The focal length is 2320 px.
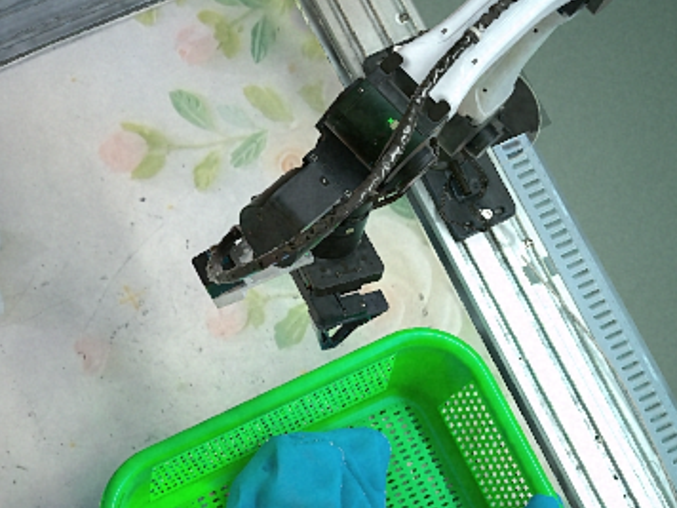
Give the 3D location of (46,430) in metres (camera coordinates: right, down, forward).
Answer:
(-0.262, 0.159, 2.070)

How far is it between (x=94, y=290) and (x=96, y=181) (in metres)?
0.105

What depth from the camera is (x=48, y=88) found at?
2.168 meters

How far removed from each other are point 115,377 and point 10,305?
116mm

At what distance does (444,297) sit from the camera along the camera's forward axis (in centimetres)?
218.6

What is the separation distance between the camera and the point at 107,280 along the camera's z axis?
6.967ft

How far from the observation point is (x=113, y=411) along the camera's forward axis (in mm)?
2088

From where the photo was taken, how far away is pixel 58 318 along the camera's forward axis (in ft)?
6.900

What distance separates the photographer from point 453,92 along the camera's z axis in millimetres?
1776

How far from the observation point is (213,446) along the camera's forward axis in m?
2.024

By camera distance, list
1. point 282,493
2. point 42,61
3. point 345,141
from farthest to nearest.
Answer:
point 42,61 > point 282,493 > point 345,141

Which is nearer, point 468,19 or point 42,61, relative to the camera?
point 468,19

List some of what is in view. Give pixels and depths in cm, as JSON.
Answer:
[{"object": "green plastic basket", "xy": [438, 373], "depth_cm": 210.2}]

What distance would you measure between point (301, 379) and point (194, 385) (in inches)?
5.10

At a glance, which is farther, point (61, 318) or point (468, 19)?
point (61, 318)

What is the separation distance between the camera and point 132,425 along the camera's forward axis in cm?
208.8

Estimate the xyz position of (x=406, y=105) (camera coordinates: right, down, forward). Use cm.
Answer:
(5.1, -11.3, 177.6)

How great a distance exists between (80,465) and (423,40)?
54.0 centimetres
